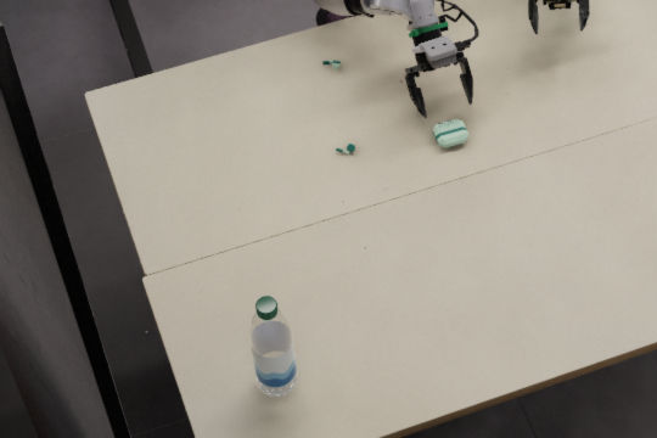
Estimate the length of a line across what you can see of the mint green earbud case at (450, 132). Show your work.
Real span ≈ 5.3 cm
Edge pixels: (435, 137), (465, 129)
Apparent span = √((465 - 435)² + (137 - 129)²) = 31 px
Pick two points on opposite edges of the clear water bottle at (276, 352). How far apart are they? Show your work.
Real span ≈ 6.0 cm
Edge pixels: (253, 355), (294, 350)
Apparent span = √((294 - 253)² + (355 - 350)²) = 41 px
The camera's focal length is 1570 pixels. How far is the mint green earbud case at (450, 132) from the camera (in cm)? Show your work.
Depth = focal length · real span / apparent span = 1570 · 5.3 / 31 = 268.4 cm
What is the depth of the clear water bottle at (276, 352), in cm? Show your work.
Depth = focal length · real span / apparent span = 1570 · 6.0 / 41 = 229.8 cm
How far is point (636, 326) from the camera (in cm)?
243.2
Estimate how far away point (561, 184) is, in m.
2.587
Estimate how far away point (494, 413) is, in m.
3.206
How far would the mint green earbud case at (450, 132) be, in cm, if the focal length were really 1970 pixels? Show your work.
Depth = focal length · real span / apparent span = 1970 · 5.3 / 31 = 336.8 cm
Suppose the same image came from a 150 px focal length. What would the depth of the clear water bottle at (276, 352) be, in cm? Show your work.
Depth = focal length · real span / apparent span = 150 · 6.0 / 41 = 22.0 cm
